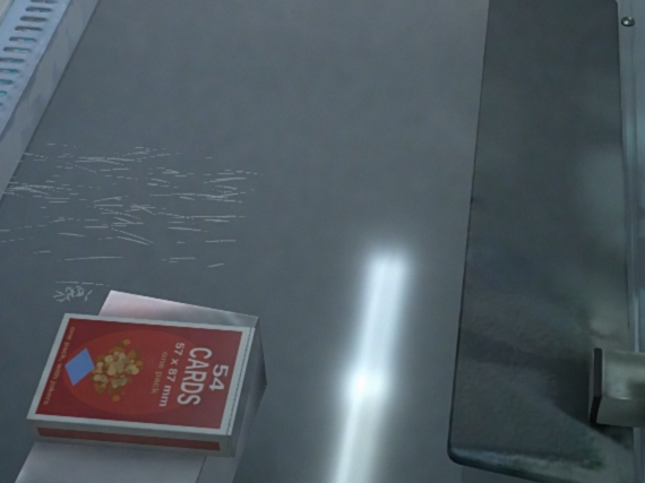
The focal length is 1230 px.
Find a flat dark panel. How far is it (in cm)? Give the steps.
Position in the image: (558, 268)
Endpoints: (466, 236), (626, 249)
Span in pixels = sqrt((626 - 466)^2 + (249 - 236)^2) = 161 px
Physical span ≈ 9.3 cm
Distance = focal length * physical span / span in pixels = 1230 * 9.3 / 161 = 71.0 cm
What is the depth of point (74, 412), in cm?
54.9
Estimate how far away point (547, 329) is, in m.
0.670
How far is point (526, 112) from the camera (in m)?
0.795
